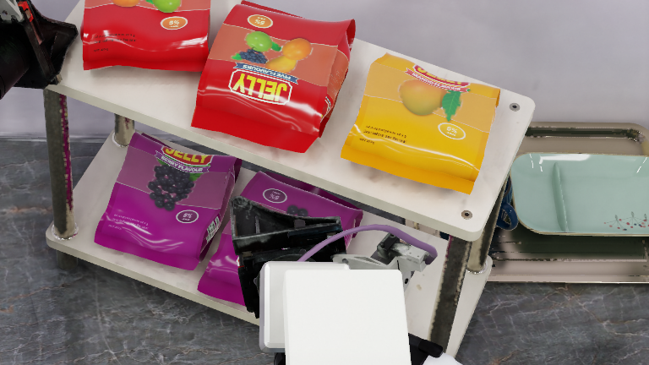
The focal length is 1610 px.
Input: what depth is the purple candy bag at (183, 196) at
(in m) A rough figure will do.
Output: 1.9 metres
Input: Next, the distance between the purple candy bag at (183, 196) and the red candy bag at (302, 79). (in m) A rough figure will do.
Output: 0.3 metres
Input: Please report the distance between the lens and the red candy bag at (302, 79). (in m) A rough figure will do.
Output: 1.6 metres
